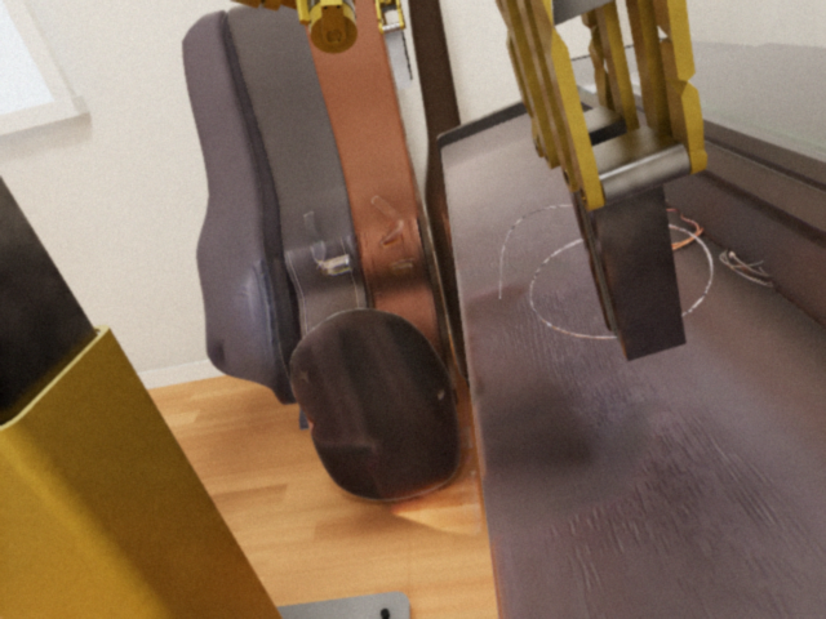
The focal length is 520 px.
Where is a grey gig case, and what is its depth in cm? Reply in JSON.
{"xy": [227, 151], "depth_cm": 129.9}
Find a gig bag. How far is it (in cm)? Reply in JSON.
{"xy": [285, 292], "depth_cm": 130.2}
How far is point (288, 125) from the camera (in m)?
1.273
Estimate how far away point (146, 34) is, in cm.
135.0
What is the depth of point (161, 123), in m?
1.458
